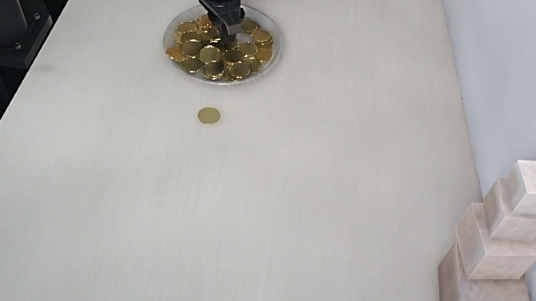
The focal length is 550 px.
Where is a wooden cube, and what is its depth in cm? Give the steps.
Location: (468, 299)
Endpoints: (438, 282), (528, 296)
Size in the image = √((528 − 438)² + (296 − 282)²) = 91 px
Real size ≈ 11.2 cm
Depth = focal length × real size / size in the image = 550 × 11.2 / 91 = 67.7 cm
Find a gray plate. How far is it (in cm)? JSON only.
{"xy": [277, 40], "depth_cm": 96.1}
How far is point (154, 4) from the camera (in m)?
1.00
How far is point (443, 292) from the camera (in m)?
0.68
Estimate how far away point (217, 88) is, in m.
0.88
